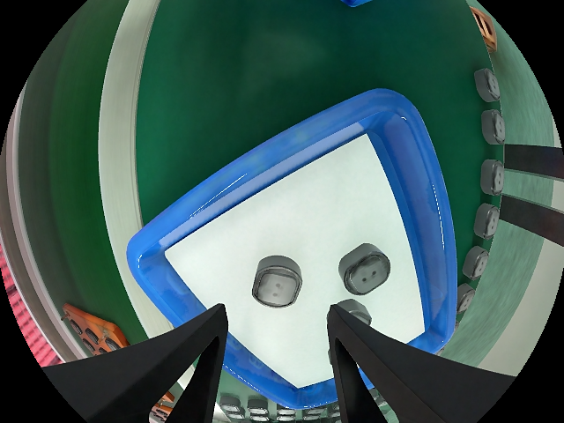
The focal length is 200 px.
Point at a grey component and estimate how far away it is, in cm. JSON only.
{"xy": [271, 284], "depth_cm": 9.4}
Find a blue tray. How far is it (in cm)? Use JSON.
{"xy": [244, 179], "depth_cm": 7.6}
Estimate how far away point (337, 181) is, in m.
0.096
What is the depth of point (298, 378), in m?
0.138
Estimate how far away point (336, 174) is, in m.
0.096
